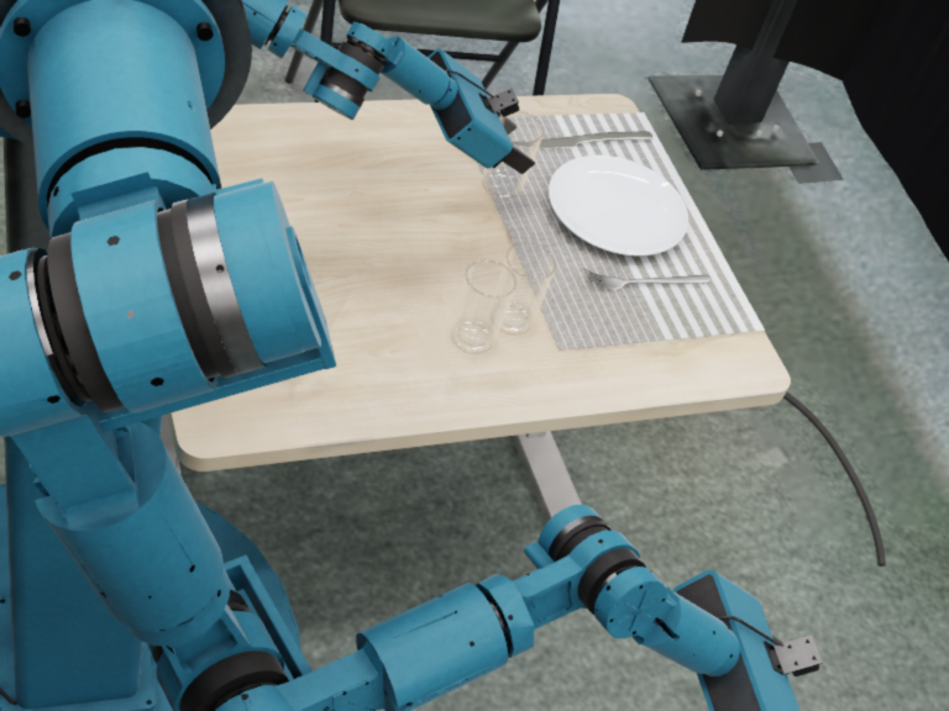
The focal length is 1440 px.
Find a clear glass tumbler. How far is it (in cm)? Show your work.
Position in the image: (496, 291)
Opposite edges: (466, 352), (496, 261)
Size in the image = √((496 − 466)² + (352 − 261)²) = 96 px
True size ≈ 12.1 cm
Depth = focal length × true size / size in the image = 1440 × 12.1 / 96 = 181.5 cm
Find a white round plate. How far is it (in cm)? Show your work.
Position in the image: (619, 187)
Opposite edges: (553, 173), (683, 237)
Size in the image = √((683 − 553)² + (237 − 173)²) = 145 px
True size ≈ 20.4 cm
Depth = focal length × true size / size in the image = 1440 × 20.4 / 145 = 202.6 cm
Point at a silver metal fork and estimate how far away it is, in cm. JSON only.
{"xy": [613, 284], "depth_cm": 192.4}
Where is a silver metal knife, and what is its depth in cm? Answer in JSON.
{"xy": [550, 143], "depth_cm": 209.6}
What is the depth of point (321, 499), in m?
2.336
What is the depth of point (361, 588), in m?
2.239
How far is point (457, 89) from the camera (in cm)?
178.7
